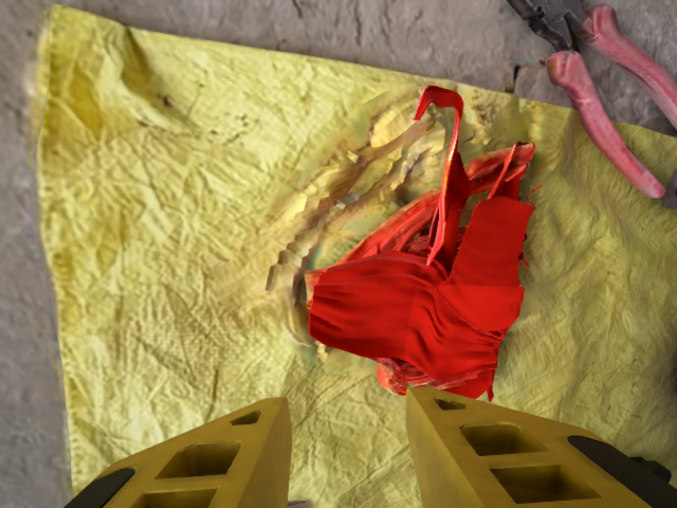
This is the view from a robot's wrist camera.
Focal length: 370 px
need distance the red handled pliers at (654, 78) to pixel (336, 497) Looks like 33.0 centimeters.
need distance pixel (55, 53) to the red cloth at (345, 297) Looks like 16.0 centimeters.
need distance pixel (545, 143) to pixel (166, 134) Looks like 20.8 centimeters.
